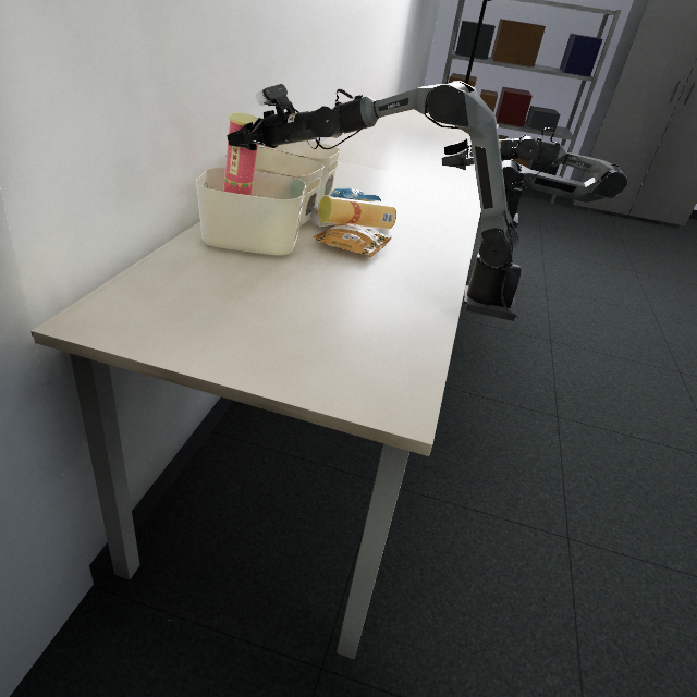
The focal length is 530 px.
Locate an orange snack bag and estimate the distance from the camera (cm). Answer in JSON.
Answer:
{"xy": [349, 237], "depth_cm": 131.9}

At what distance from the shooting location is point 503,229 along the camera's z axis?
3.303 ft

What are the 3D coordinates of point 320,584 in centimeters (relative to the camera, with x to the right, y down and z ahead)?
(-7.3, 61.9, 140.2)

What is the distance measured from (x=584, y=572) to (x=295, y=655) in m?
0.854

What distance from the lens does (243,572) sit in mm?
1403

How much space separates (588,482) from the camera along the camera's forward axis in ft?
6.024

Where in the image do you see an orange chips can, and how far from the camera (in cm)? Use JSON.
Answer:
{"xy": [374, 210], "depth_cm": 142.4}

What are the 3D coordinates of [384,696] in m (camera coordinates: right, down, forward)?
(0.082, 0.781, 1.199)

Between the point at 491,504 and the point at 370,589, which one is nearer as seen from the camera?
the point at 370,589

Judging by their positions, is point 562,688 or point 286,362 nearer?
point 286,362

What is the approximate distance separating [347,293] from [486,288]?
0.291 m

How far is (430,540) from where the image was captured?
155.9 cm

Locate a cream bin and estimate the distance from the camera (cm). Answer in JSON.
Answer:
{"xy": [227, 220], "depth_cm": 121.2}

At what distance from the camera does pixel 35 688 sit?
1.125m

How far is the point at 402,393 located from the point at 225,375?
0.293 meters

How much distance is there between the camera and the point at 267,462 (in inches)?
68.05

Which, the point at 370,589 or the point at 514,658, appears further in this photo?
the point at 514,658

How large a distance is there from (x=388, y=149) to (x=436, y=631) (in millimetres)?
1805

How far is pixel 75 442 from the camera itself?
1.107 m

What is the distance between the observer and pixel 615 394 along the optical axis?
2297mm
